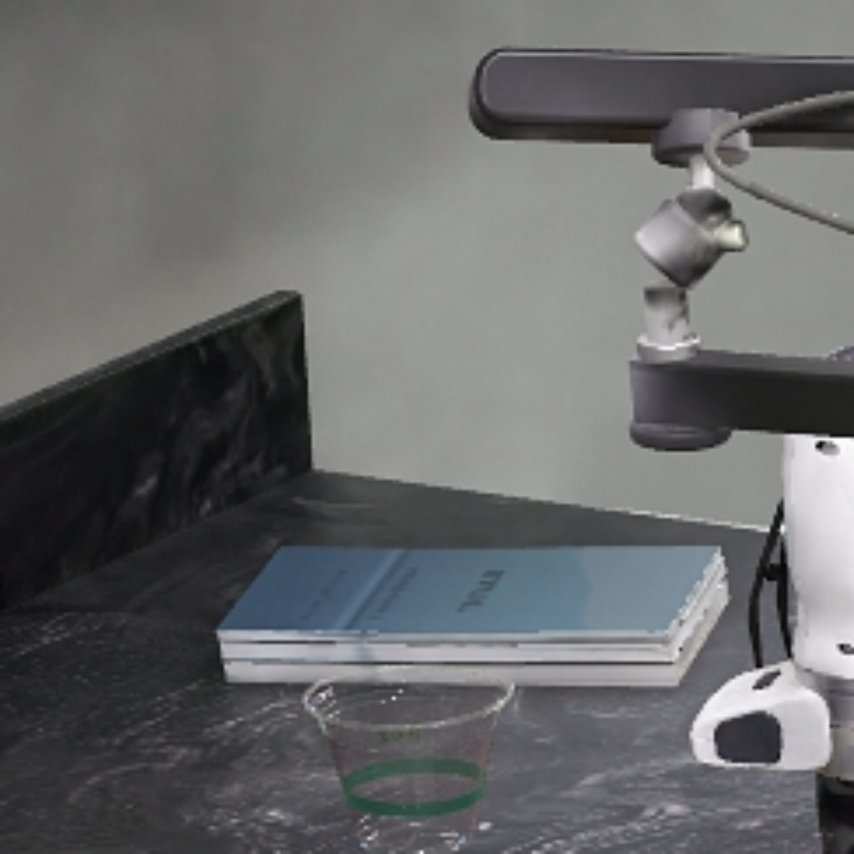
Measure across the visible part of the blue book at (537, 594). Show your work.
Real span ≈ 23.2 cm
Edges: (245, 594), (696, 594)
Span in pixels = 696 − 245 = 451 px
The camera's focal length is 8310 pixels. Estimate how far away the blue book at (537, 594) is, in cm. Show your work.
Distance from the camera = focal length × real span ÷ span in pixels = 8310 × 23.2 ÷ 451 = 427.5 cm
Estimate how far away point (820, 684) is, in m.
3.54
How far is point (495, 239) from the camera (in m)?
4.67
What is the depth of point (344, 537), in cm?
440.0
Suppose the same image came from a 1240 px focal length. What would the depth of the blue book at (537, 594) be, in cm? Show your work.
Distance from the camera = focal length × real span ÷ span in pixels = 1240 × 23.2 ÷ 451 = 63.8 cm
